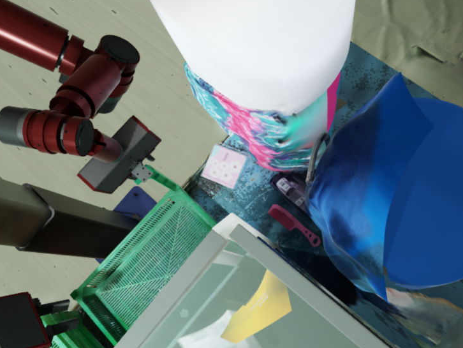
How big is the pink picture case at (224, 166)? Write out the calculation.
Real size ≈ 10.9 cm
Opposite edges: (207, 159), (240, 173)
Size in the image = √((240 − 207)² + (173 − 159)²) = 36 px
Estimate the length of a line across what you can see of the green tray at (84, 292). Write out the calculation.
Real size ≈ 41.3 cm
Opposite edges: (92, 320), (200, 206)
Size in the image = √((200 − 92)² + (320 − 206)²) = 157 px
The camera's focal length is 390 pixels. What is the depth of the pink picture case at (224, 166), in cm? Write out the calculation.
Distance = focal length × real size / size in the image = 390 × 10.9 / 36 = 118.1 cm
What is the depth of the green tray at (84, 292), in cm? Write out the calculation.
Distance = focal length × real size / size in the image = 390 × 41.3 / 157 = 102.6 cm
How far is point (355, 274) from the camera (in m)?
0.841
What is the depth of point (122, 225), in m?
1.650
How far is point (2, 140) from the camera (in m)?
0.556
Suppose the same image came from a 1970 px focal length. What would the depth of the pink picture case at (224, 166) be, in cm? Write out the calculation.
Distance = focal length × real size / size in the image = 1970 × 10.9 / 36 = 596.5 cm
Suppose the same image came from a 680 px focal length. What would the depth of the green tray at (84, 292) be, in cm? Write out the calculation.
Distance = focal length × real size / size in the image = 680 × 41.3 / 157 = 178.9 cm
